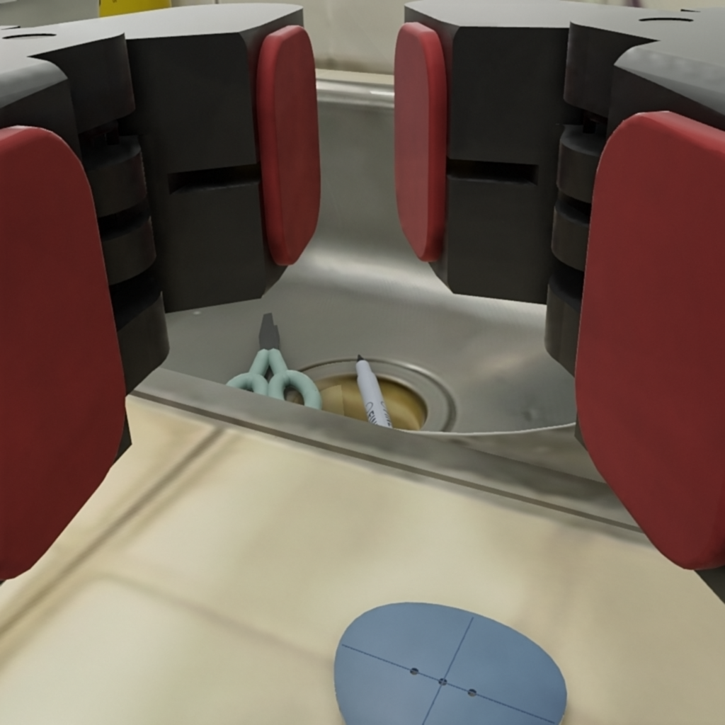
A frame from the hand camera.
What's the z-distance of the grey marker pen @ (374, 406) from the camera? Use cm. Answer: 48.3 cm, roughly.
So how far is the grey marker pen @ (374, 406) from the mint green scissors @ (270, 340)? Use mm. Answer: Roughly 113 mm in a straight line.
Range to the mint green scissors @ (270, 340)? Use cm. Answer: Depth: 56.4 cm.
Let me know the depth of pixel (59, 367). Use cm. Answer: 7.3 cm from the camera.
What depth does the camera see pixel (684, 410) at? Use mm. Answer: Roughly 65 mm.
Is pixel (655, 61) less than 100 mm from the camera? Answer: yes
